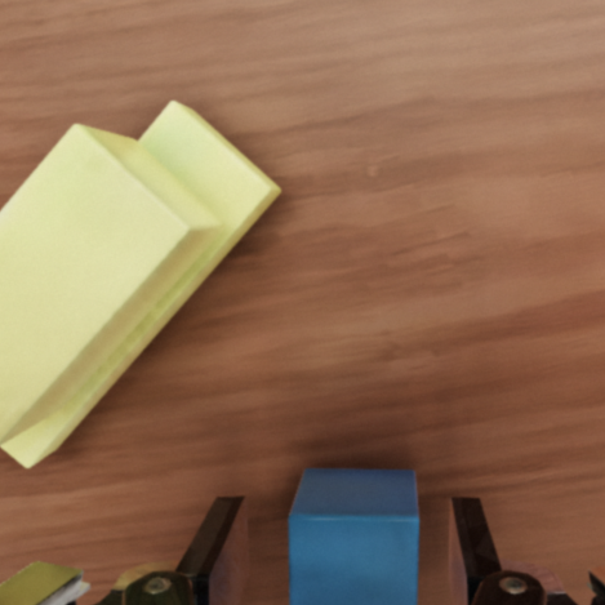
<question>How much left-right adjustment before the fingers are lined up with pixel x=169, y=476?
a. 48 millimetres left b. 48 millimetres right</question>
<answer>a.</answer>
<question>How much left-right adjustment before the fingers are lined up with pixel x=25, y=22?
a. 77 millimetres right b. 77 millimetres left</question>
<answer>b.</answer>
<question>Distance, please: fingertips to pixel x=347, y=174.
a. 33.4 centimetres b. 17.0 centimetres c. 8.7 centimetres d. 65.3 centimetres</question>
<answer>c.</answer>
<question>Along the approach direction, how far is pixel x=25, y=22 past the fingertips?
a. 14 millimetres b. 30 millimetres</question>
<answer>a.</answer>
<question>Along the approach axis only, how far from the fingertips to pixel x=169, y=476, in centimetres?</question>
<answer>1.2 centimetres</answer>
